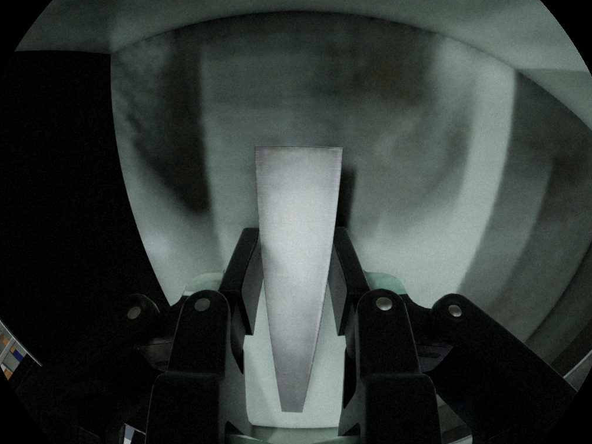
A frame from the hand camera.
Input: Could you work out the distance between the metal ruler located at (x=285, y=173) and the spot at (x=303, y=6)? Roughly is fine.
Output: About 6 centimeters.
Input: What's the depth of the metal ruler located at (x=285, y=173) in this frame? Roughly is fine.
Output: Roughly 7 centimeters.
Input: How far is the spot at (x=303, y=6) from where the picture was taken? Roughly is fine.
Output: Close to 5 centimeters.
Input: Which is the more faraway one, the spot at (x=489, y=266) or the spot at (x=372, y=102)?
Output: The spot at (x=489, y=266), by depth.
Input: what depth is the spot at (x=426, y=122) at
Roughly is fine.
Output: Its depth is about 7 centimeters.
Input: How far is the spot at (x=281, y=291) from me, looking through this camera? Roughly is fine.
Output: 9 centimeters, roughly.
